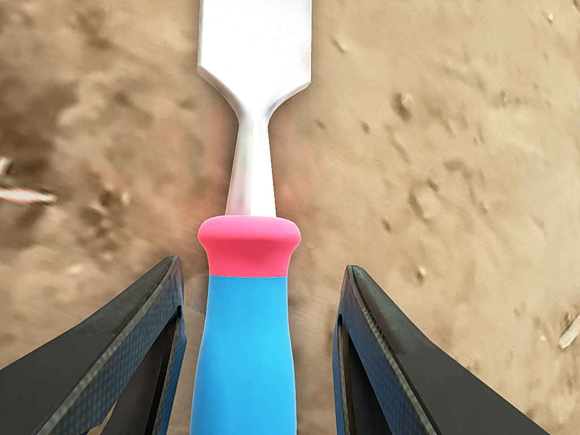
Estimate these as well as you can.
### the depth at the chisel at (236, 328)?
The chisel at (236, 328) sits about 10.7 cm away.

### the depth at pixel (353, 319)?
Pixel (353, 319) sits about 8.5 cm away.

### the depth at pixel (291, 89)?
Pixel (291, 89) sits about 12.4 cm away.

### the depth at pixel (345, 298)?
Pixel (345, 298) sits about 9.3 cm away.

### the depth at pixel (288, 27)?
Pixel (288, 27) sits about 12.5 cm away.

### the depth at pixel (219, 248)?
Pixel (219, 248) sits about 10.9 cm away.

